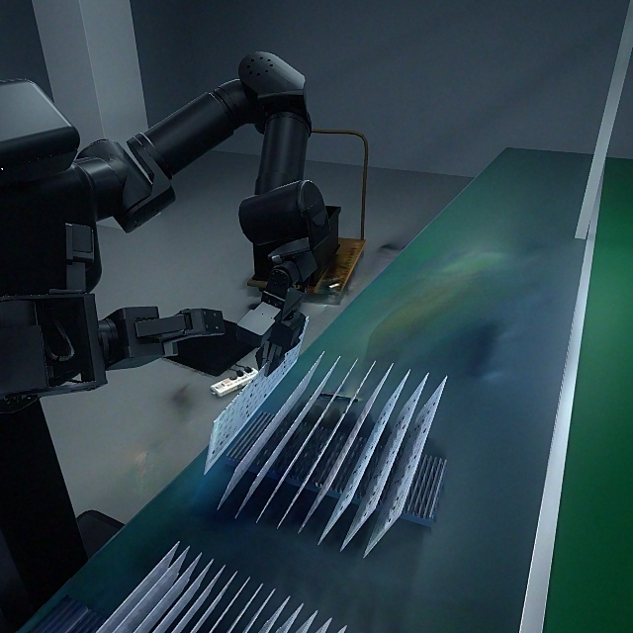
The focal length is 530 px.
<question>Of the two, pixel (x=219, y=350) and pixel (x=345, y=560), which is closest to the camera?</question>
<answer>pixel (x=345, y=560)</answer>
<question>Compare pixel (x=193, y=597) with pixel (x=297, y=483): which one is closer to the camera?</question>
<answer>pixel (x=193, y=597)</answer>
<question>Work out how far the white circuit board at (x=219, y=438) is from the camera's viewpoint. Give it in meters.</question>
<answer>0.880 m</answer>
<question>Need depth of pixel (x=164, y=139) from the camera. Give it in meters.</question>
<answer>0.895 m</answer>
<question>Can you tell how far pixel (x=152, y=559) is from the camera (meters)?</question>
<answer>0.842 m</answer>
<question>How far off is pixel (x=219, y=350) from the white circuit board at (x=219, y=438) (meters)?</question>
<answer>1.875 m</answer>
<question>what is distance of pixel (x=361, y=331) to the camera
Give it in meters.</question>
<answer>1.478 m</answer>
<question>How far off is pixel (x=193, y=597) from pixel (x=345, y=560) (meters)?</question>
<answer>0.236 m</answer>
